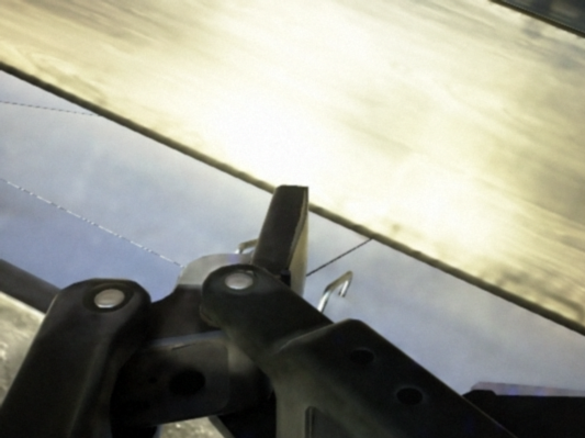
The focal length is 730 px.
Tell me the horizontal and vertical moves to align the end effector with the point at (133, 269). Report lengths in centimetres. 20.4 to the left and 19.8 down
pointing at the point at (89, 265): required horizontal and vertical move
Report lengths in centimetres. 22.4 to the left and 18.0 down
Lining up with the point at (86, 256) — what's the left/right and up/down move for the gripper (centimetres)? 23.2 to the left and 18.2 down
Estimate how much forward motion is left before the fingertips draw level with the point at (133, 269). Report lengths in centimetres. 29.7
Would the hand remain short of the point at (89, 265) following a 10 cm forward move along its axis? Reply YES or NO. YES
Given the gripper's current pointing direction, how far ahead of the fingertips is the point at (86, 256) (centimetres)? 28.8
